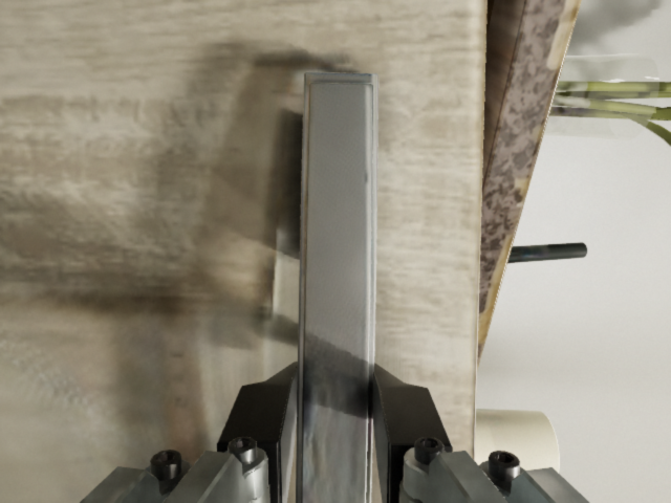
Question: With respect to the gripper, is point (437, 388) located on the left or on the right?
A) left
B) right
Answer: B

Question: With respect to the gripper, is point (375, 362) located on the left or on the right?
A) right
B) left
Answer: A

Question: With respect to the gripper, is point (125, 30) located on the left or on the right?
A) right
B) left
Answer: B

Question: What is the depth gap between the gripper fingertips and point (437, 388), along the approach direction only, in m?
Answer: 0.006 m

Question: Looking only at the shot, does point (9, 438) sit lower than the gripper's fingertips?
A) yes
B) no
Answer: A

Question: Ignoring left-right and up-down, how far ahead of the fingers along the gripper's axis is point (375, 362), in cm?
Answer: 0.6 cm

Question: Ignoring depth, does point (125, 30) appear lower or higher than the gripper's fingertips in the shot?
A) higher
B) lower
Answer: A

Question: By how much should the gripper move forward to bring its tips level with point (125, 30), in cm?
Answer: 1.4 cm

